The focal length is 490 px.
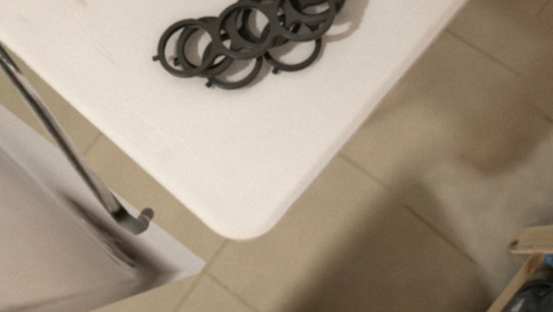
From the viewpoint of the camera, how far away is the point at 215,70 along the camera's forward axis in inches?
16.62

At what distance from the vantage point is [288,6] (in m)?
0.429

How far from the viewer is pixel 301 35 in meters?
0.415

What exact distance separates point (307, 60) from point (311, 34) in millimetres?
29

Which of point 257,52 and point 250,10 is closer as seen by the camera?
point 257,52

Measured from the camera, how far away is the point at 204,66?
1.373ft

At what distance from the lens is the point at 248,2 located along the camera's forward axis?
429mm

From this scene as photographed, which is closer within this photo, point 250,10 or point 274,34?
point 274,34

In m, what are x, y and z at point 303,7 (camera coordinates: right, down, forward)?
(0.024, -0.133, 0.440)

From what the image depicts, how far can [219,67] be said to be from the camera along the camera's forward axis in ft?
1.386

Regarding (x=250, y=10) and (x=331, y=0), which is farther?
(x=250, y=10)

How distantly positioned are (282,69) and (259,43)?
32mm

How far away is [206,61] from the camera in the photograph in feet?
1.376

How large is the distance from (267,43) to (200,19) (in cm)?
7.3

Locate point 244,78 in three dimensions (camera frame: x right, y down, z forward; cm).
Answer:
(-2.8, -6.9, 42.9)

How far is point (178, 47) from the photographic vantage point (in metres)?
0.432

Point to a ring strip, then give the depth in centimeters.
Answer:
(295,68), 43.7 centimeters

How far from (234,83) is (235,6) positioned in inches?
2.65
